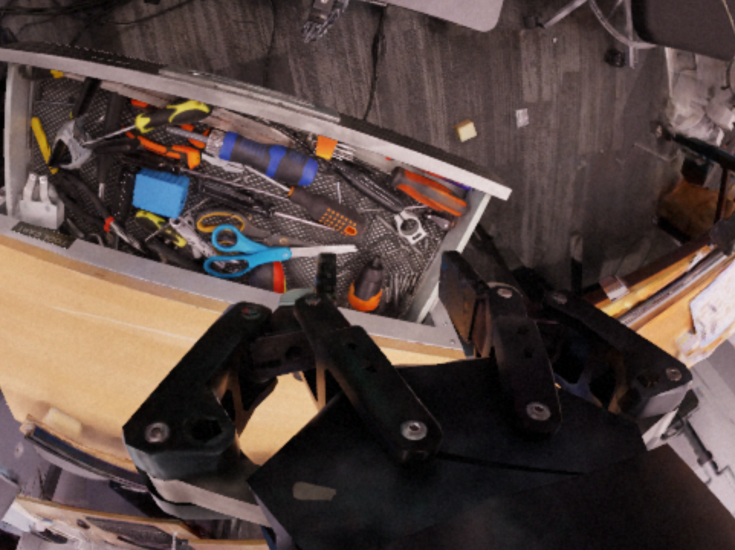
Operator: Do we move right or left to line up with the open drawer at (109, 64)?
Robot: left
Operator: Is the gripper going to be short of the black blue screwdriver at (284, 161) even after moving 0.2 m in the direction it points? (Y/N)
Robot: Y
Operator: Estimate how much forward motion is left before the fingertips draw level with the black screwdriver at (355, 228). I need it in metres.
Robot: 0.307
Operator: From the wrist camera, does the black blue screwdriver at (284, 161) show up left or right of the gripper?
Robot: left
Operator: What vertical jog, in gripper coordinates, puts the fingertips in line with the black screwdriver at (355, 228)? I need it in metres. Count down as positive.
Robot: 0.083
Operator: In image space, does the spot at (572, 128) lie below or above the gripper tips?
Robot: above
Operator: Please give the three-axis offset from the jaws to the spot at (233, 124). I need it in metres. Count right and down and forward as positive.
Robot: -0.125, -0.047, 0.301
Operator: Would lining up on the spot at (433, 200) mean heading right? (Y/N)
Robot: Y
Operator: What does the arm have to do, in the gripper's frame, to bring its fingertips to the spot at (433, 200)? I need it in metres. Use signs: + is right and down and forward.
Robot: 0.111, 0.048, 0.301
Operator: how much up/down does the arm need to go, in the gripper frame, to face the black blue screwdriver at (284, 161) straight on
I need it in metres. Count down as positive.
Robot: -0.005
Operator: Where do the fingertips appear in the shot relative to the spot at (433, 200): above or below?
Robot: below
